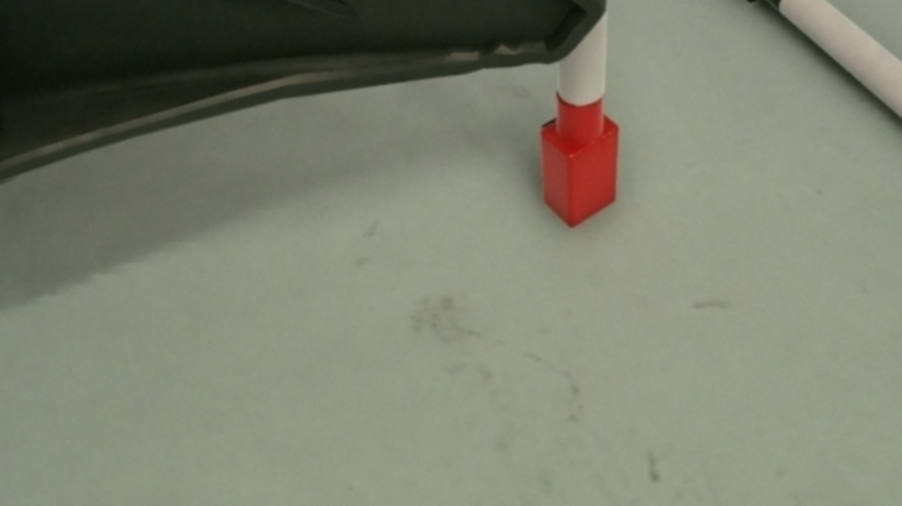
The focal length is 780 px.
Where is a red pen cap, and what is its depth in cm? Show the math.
Position in the image: (571, 150)
Endpoints: (541, 158), (618, 161)
Apparent size = √((618 − 541)² + (161 − 158)²) = 77 px
True size ≈ 1.7 cm
Depth = focal length × true size / apparent size = 780 × 1.7 / 77 = 17.2 cm
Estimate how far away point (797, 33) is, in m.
0.211
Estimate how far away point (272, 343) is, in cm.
16.4
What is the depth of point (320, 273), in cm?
17.4
